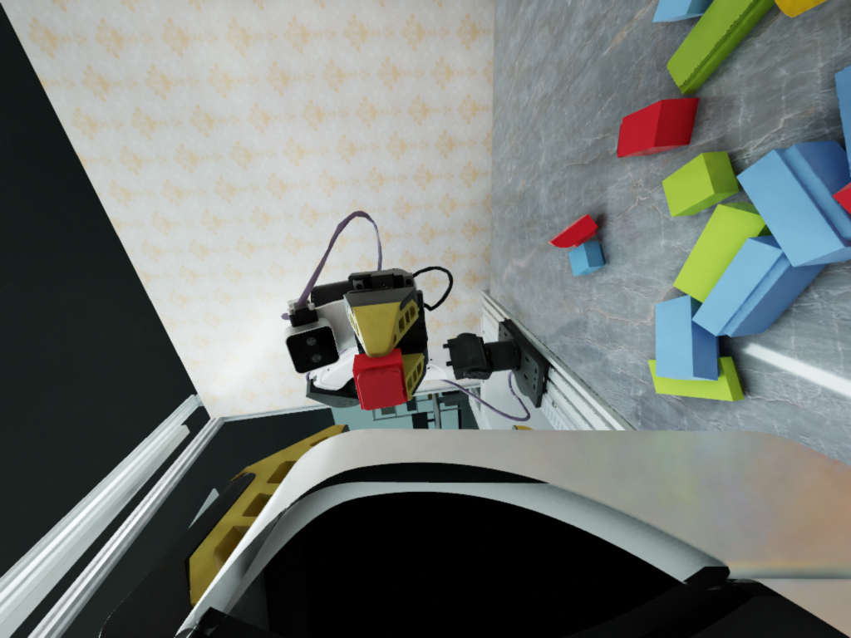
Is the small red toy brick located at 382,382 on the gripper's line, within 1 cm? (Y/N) N
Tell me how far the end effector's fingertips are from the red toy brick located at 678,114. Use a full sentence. The gap between the jaw tips and the red toy brick located at 678,114 is about 29.9 cm.
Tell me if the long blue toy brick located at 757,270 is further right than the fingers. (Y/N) Y
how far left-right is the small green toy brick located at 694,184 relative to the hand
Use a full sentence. The horizontal offset in the image from the tool tip to the small green toy brick located at 694,184 is 19.5 cm to the right.
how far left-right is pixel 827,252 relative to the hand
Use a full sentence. To be in line with pixel 827,252, the fingertips should slide 19.9 cm to the right.
